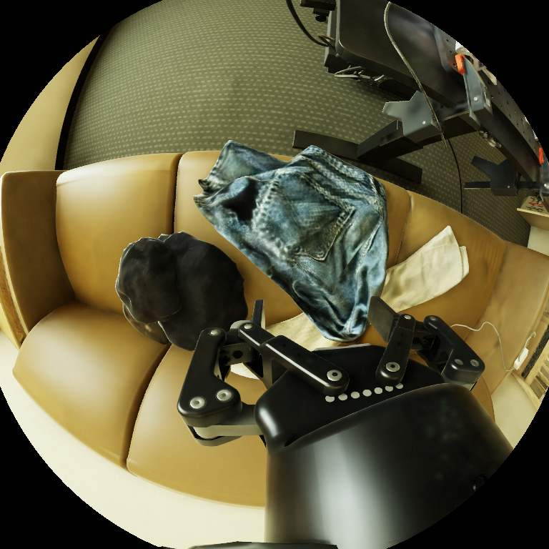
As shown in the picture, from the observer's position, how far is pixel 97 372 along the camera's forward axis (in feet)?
1.07

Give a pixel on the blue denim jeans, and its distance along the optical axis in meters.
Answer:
(271, 207), 0.301 meters

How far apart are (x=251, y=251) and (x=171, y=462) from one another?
448mm

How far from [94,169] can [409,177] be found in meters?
1.13

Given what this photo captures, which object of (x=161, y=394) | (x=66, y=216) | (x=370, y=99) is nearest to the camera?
(x=161, y=394)

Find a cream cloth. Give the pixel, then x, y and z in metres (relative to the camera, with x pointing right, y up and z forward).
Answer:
(427, 271), at (0.409, 0.007, 0.438)

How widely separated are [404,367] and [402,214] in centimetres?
47.8

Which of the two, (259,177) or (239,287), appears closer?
(259,177)

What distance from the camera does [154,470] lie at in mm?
224

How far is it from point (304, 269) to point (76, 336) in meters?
0.67

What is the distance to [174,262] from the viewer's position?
1.065 ft

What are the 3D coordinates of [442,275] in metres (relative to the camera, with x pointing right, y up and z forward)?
(0.461, -0.003, 0.427)

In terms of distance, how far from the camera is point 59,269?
19.63 inches

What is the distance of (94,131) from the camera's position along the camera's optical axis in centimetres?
65.3

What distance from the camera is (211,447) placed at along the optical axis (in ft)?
0.94

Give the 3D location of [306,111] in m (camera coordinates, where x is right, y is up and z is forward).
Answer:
(0.137, 0.698, 0.676)

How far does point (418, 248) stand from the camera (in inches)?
17.46

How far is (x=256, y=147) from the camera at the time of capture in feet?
2.42

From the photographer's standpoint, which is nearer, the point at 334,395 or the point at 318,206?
the point at 334,395
